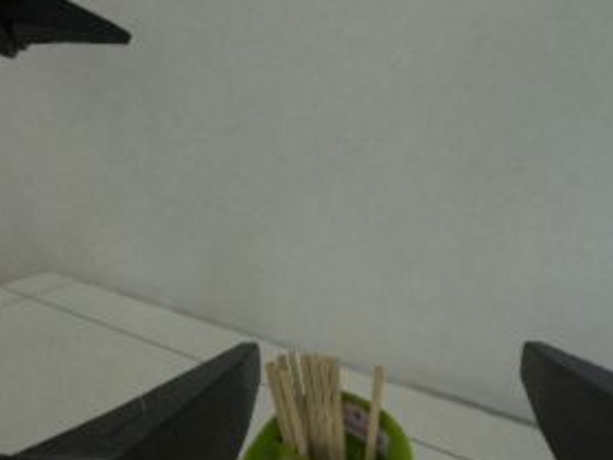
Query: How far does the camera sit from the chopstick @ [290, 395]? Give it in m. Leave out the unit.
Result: 0.270
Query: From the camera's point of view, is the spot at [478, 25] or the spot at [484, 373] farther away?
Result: spot at [484, 373]
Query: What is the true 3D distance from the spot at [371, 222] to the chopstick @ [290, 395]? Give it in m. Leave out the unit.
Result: 0.307
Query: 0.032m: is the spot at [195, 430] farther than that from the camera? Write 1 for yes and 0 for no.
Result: 1
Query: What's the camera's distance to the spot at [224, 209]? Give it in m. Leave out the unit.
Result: 0.664
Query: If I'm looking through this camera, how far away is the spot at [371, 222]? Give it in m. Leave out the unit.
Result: 0.537
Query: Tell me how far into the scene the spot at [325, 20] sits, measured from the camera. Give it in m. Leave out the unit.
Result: 0.511
